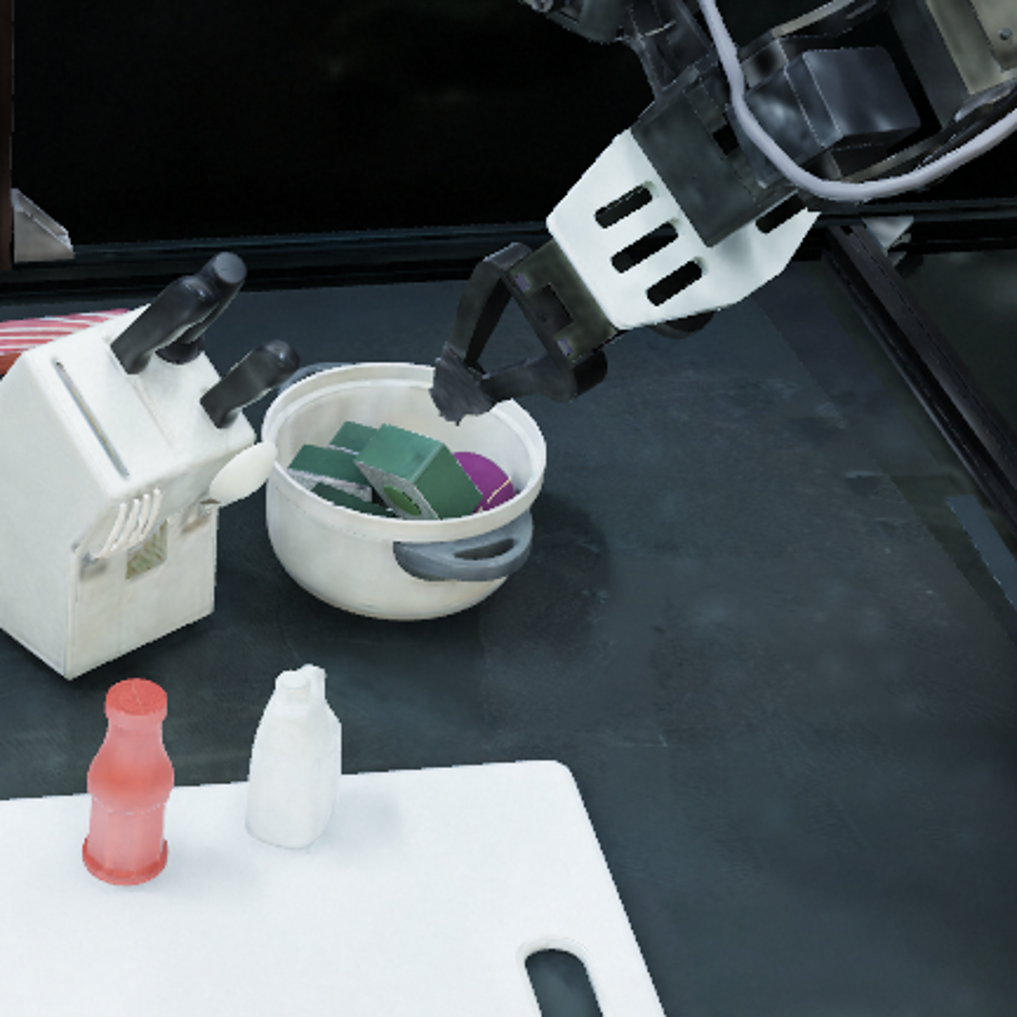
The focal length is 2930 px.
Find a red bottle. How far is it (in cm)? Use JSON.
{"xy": [140, 787], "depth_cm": 101.0}
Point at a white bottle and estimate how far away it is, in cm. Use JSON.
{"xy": [290, 815], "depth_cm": 104.9}
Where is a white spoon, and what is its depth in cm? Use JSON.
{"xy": [236, 488], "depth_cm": 109.4}
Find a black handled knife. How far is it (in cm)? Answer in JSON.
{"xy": [274, 363], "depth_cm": 105.3}
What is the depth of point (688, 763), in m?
1.137
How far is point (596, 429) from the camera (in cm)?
132.2
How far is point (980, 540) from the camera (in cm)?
128.5
